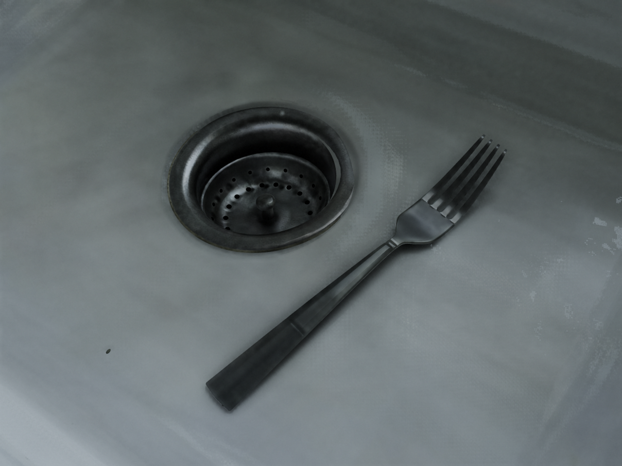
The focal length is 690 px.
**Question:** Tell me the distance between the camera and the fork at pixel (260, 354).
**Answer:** About 339 millimeters

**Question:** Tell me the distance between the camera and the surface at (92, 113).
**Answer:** About 448 millimeters

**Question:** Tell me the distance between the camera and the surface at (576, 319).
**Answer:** About 342 millimeters

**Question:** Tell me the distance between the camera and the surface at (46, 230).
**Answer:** About 398 millimeters

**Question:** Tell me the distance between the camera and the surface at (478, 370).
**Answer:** About 332 millimeters

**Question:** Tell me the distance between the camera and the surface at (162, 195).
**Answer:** About 410 millimeters

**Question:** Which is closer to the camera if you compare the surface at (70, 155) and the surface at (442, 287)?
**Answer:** The surface at (442, 287)

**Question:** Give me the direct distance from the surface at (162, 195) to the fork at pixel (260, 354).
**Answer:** About 126 millimeters

